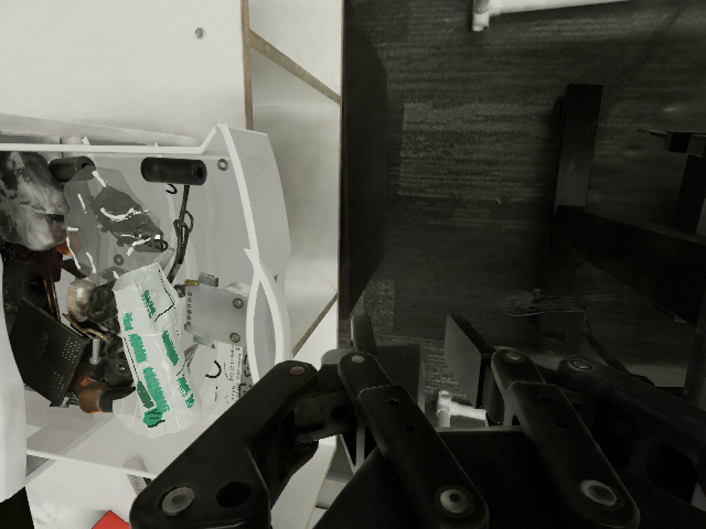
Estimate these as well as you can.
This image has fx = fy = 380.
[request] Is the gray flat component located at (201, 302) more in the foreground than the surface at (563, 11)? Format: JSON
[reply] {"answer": true}
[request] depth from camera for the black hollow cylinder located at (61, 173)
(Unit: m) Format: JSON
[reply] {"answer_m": 0.188}
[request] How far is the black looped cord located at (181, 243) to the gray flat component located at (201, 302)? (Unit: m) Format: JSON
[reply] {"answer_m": 0.033}
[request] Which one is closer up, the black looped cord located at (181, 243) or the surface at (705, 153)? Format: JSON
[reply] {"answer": "black looped cord located at (181, 243)"}
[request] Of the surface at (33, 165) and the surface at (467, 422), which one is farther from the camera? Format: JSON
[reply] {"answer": "surface at (467, 422)"}
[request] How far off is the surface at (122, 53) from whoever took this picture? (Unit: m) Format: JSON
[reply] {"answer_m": 0.297}
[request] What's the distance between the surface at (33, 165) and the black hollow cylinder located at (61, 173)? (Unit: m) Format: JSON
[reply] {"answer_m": 0.011}
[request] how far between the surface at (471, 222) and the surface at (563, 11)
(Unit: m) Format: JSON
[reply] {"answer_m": 0.545}
